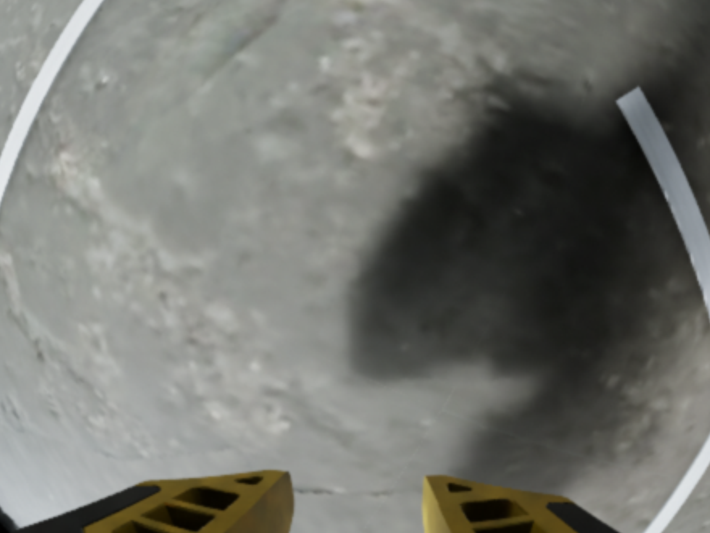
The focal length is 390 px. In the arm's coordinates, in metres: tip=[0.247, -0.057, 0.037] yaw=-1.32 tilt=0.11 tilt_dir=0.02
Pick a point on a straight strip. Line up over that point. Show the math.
Straight strip: pixel (657, 154)
Spot straight below the gripper: (361, 427)
Gap right in the picture ≈ 0.110 m
Gap up in the picture ≈ 0.097 m
Picture right, in the arm's axes = (cos(yaw), sin(yaw)) = (cos(-1.32), sin(-1.32)) = (0.248, -0.969)
Picture up, in the arm's axes = (-sin(yaw), cos(yaw)) = (0.969, 0.248)
Move = gap right × picture right + gap up × picture up = 0.110 × (0.248, -0.969) + 0.097 × (0.969, 0.248) = (0.121, -0.083) m
Target = tip + move = (0.247, -0.057) + (0.121, -0.083) = (0.368, -0.140) m
Length of the move = √(0.121² + (-0.083)²) = 0.147 m
Already lined up (within 0.02 m)? 0.147 ≥ 0.02, so no
